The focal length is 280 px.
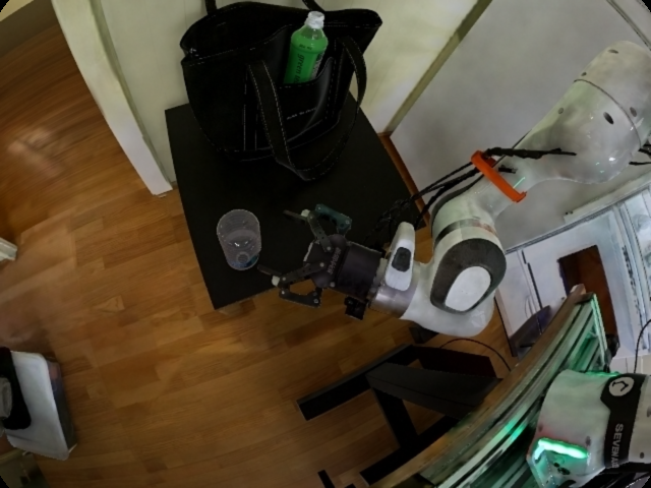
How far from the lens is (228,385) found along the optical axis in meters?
0.839

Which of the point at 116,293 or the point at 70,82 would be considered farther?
the point at 70,82

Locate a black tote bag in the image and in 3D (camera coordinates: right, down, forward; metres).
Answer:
(235, 60), at (-0.140, -0.285, 0.346)

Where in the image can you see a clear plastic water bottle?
(239, 242)

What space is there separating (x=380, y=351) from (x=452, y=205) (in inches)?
31.75

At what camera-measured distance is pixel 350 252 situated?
1.213 ft

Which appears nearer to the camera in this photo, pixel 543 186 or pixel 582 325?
pixel 582 325

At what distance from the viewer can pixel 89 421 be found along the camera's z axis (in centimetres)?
62.5

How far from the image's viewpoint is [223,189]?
0.580m

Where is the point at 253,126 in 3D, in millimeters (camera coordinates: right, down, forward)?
(-146, -239, 512)

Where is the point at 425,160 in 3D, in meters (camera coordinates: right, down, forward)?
(0.439, -0.368, 1.115)

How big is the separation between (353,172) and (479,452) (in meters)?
0.634

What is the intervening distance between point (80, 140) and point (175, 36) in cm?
99.6

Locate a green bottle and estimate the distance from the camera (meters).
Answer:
[300,60], 0.406 meters

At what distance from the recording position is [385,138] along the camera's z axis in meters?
1.335

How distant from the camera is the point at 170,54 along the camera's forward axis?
47.7cm

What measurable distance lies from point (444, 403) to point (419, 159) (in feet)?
3.287

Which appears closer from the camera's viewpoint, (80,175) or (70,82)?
(80,175)

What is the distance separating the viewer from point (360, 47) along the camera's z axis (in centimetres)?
52.5

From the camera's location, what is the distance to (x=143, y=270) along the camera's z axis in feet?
2.860

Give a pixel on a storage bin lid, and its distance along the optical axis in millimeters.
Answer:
(39,363), 535 millimeters
